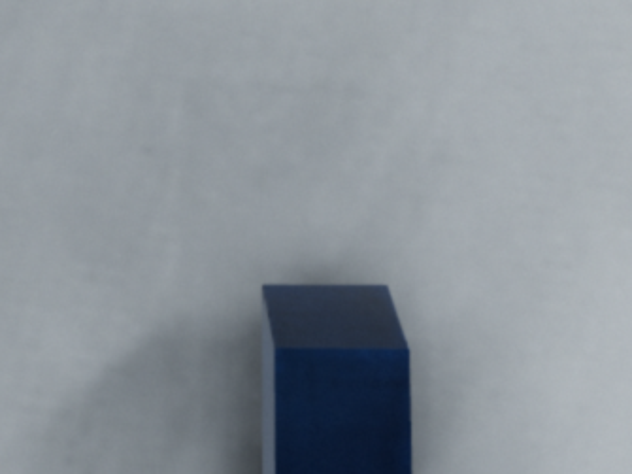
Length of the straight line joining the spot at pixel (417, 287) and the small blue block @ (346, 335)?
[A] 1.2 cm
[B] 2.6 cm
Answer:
B
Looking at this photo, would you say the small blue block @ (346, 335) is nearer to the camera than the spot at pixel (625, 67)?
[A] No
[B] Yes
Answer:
B
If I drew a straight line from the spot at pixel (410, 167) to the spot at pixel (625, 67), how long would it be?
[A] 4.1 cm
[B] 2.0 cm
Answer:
B
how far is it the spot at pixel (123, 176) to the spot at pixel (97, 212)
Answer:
0.4 cm.
